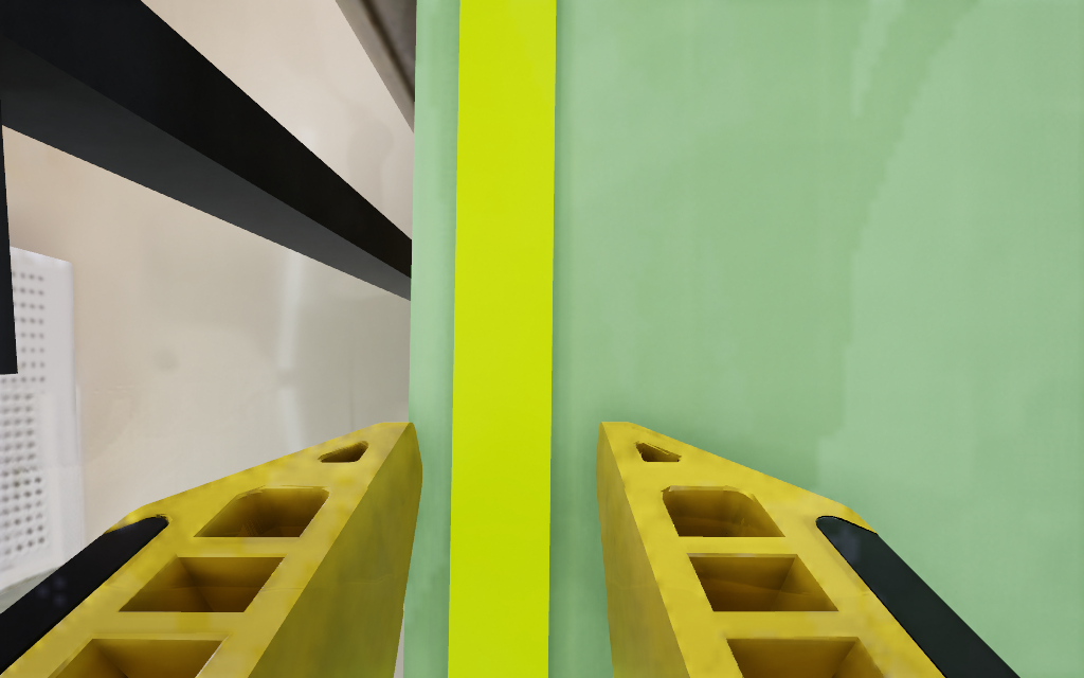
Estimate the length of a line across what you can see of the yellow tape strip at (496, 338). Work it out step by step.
Actual size ≈ 1.8 cm
Edges: (454, 338), (551, 339)
Size in pixels = sqrt((551 - 454)^2 + (339 - 338)^2) = 97 px
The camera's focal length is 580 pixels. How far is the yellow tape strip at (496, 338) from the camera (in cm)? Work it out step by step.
Distance from the camera = focal length * actual size / size in pixels = 580 * 1.8 / 97 = 10.8 cm
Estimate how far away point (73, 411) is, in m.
0.942
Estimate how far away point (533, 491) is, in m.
0.107
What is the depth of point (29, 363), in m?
0.863
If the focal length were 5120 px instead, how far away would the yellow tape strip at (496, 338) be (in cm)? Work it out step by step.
Distance from the camera = focal length * actual size / size in pixels = 5120 * 1.8 / 97 = 95.0 cm
